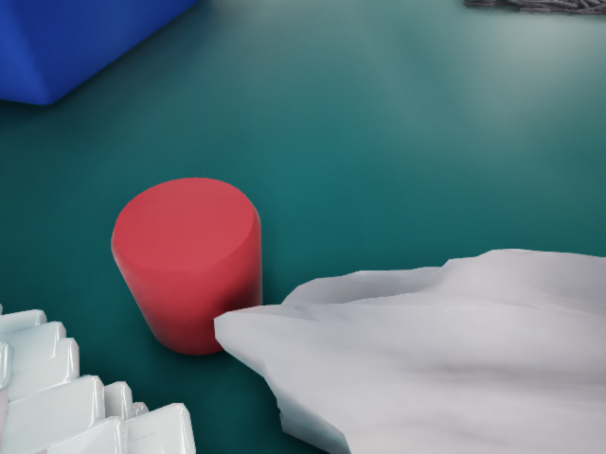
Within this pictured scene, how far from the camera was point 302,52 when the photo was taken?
0.329 meters

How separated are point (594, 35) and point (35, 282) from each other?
501 mm

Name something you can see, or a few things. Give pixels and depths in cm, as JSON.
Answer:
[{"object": "red cylinder", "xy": [206, 250], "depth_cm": 10.7}]

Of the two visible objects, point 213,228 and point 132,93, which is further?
point 132,93

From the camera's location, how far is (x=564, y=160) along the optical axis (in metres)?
0.227

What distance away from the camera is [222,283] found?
10.9cm

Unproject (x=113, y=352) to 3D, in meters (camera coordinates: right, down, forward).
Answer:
(-0.065, 0.043, 0.134)

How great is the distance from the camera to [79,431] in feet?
0.261

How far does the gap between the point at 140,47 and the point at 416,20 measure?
0.269m

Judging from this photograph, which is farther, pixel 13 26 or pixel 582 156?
pixel 582 156

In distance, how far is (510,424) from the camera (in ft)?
0.241

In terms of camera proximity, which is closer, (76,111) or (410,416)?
(410,416)

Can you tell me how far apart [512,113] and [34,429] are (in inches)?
11.61

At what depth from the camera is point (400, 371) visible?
0.089m

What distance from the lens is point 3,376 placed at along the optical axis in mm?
85

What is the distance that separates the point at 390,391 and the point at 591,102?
299mm

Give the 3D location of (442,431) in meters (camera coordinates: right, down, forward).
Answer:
(0.028, 0.041, 0.079)

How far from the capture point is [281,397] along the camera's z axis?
9.7 cm
